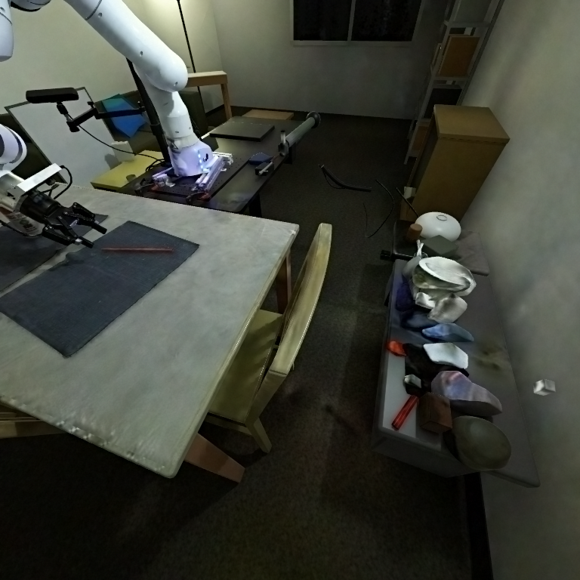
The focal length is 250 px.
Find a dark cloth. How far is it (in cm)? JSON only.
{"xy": [413, 351], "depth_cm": 85.9}
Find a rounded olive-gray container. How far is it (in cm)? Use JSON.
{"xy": [491, 444], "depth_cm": 59.7}
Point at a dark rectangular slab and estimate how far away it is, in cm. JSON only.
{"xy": [252, 132], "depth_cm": 151.3}
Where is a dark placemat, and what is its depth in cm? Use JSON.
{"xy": [106, 281], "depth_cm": 69.4}
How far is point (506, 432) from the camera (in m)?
0.703
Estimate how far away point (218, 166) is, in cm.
114.7
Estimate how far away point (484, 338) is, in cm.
90.0
